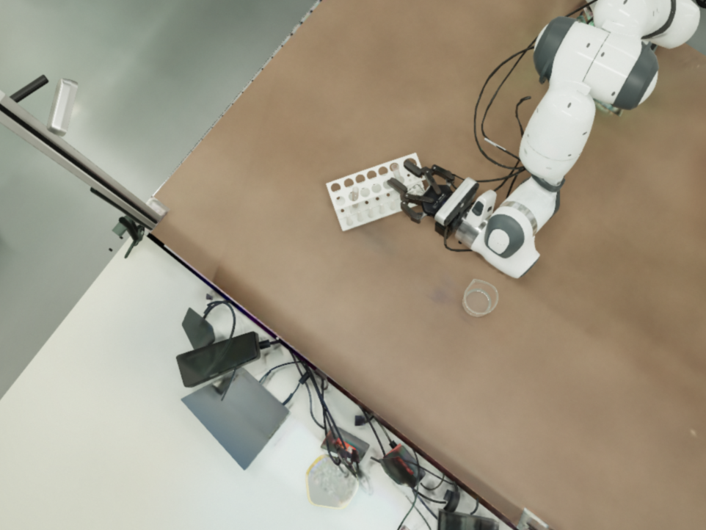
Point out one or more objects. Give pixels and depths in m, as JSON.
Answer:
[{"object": "glass beaker", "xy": [479, 302], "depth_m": 1.852}]

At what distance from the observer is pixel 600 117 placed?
1.916m

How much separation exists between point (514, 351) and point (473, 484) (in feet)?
1.048

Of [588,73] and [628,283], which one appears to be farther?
[628,283]

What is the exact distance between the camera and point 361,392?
1828 mm

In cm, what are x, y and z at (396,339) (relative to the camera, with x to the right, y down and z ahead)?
(10.4, 17.8, 185.0)

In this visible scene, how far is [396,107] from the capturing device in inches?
76.71

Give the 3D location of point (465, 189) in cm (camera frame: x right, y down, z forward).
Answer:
(24.3, -16.2, 167.4)

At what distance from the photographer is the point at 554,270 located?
1.858 meters

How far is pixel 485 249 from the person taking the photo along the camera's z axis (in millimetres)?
1700

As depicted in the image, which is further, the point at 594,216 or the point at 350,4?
the point at 350,4

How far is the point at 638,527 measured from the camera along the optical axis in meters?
1.750

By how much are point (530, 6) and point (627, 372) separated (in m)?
0.942

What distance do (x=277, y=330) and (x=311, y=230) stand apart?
0.260 meters

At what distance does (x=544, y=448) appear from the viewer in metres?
1.790

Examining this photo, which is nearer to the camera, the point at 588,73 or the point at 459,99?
the point at 588,73

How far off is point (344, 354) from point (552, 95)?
80.0 centimetres

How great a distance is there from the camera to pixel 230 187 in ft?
6.352
